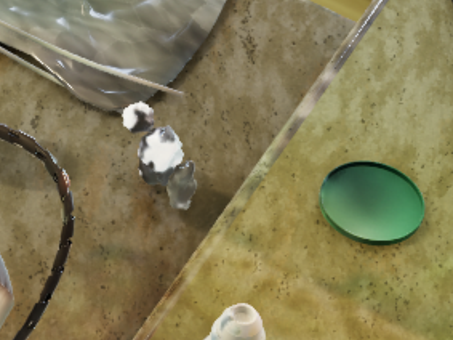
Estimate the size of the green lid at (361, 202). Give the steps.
Actual size ≈ 8.9 cm
Edges: (318, 202), (424, 202)
Size in the image = 424 - 318 = 106 px
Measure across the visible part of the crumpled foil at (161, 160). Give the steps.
Actual size ≈ 9.8 cm
Edges: (128, 106), (188, 203)
Size in the image = √((188 - 128)² + (203 - 106)²) = 114 px
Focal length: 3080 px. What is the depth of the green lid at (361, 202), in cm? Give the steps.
Distance from the camera = focal length × actual size / size in the image = 3080 × 8.9 / 106 = 258.6 cm
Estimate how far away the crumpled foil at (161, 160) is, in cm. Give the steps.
Distance from the camera = focal length × actual size / size in the image = 3080 × 9.8 / 114 = 264.8 cm
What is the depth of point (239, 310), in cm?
212.3
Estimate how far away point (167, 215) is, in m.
2.665
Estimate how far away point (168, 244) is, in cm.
264.3
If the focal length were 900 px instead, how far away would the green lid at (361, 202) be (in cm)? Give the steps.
Distance from the camera = focal length × actual size / size in the image = 900 × 8.9 / 106 = 75.6 cm
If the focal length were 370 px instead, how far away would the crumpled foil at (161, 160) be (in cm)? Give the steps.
Distance from the camera = focal length × actual size / size in the image = 370 × 9.8 / 114 = 31.8 cm
